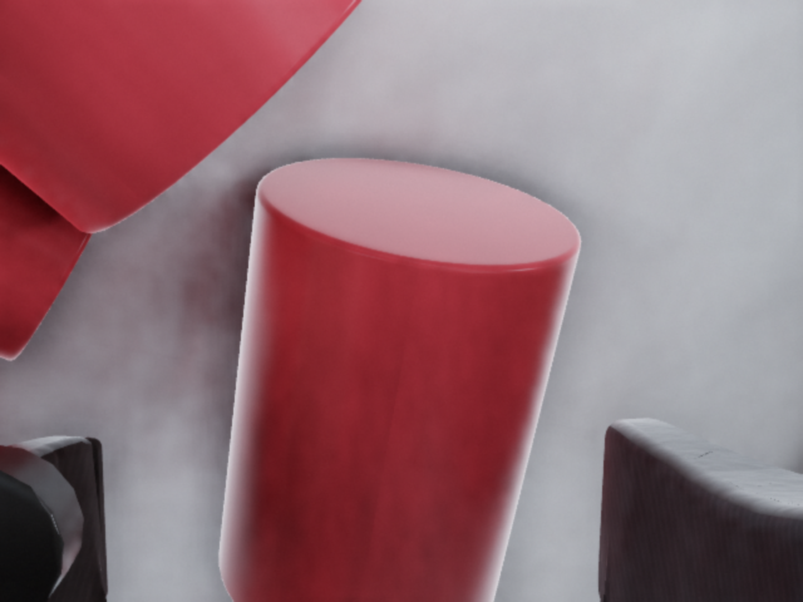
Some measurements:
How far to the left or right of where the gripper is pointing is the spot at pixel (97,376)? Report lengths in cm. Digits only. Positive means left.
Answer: +3.4
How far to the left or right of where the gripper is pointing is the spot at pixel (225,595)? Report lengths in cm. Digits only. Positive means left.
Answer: +2.0
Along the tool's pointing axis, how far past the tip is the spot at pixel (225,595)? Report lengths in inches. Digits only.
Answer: 1.0
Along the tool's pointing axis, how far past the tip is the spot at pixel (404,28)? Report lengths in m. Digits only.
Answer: 0.011
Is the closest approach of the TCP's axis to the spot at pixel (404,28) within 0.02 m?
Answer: No.
